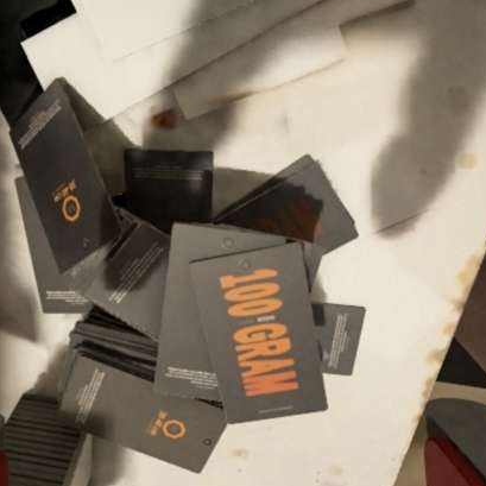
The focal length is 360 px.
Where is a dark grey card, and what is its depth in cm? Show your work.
Position in the image: (263, 342)
Edges: (208, 344), (314, 325)
Apparent size = √((314 − 208)² + (344 − 325)²) = 108 px
True size ≈ 5.0 cm
Distance = focal length × true size / apparent size = 360 × 5.0 / 108 = 16.7 cm
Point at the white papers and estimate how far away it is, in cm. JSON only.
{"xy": [207, 21], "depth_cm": 17.8}
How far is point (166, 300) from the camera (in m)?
0.17
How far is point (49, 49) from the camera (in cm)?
18.4
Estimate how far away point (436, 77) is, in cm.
18.4
